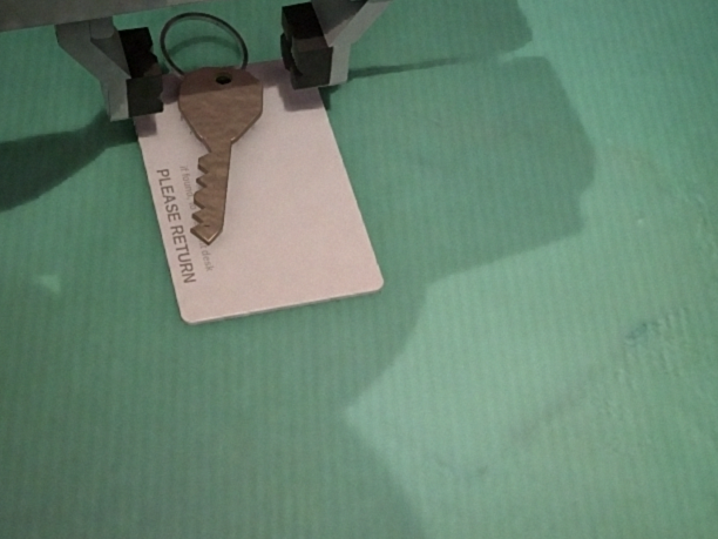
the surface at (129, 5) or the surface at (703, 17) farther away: The surface at (703, 17).
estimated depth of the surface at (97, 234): 14.6 in.
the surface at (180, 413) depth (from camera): 13.4 in.
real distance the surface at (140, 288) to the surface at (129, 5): 3.0 in.
